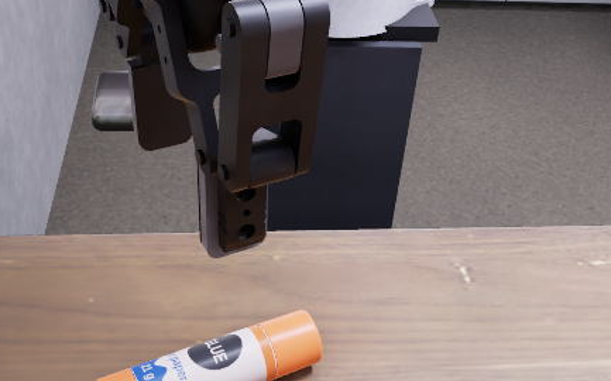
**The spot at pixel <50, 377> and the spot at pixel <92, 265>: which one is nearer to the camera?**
The nearer one is the spot at pixel <50, 377>.

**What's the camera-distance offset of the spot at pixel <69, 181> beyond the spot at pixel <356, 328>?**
145.2 centimetres farther.

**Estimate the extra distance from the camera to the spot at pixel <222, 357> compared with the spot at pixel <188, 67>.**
The spot at pixel <222, 357> is 14.1 centimetres farther back.

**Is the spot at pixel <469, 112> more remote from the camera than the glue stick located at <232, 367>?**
Yes

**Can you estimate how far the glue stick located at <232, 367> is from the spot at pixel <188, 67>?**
I'd say 18.3 centimetres.

